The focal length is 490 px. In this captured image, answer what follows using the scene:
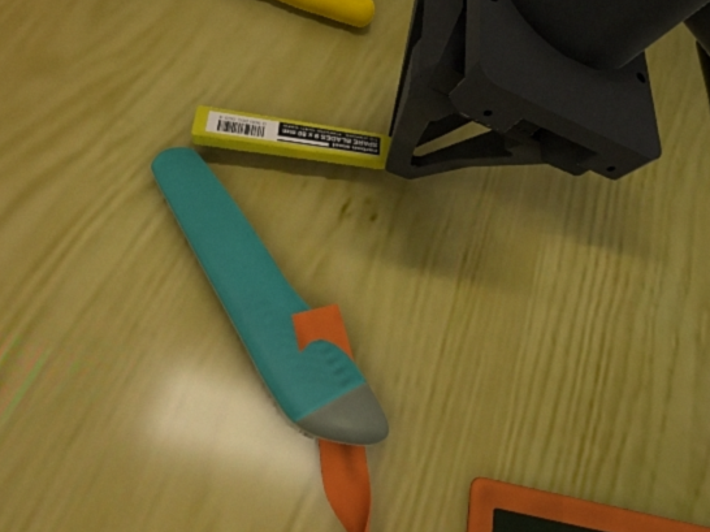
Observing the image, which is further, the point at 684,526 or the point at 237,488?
the point at 684,526

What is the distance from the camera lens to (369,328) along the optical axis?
0.718ft

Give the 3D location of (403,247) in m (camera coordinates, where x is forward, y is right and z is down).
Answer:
(0.237, 0.023, -0.009)

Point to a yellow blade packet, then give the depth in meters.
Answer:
(327, 146), 0.225 meters

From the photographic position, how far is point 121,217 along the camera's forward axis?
0.22 m

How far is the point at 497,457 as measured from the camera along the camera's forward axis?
20.9cm

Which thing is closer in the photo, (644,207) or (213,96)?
(213,96)

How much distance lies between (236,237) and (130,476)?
0.329 ft

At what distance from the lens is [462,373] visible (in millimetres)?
219

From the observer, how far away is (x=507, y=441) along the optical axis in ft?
0.70

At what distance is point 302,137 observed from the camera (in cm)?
22.4

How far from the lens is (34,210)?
21.0cm

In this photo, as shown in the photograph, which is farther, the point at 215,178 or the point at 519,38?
the point at 215,178

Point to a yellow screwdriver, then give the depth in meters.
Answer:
[349,13], 0.270 meters

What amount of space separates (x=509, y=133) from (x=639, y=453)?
0.512ft

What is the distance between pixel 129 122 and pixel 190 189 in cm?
5.4

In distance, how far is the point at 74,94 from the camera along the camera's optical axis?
0.23 meters

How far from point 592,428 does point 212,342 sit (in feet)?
0.56

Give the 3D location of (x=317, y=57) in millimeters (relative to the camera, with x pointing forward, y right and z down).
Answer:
(270, -21, -116)
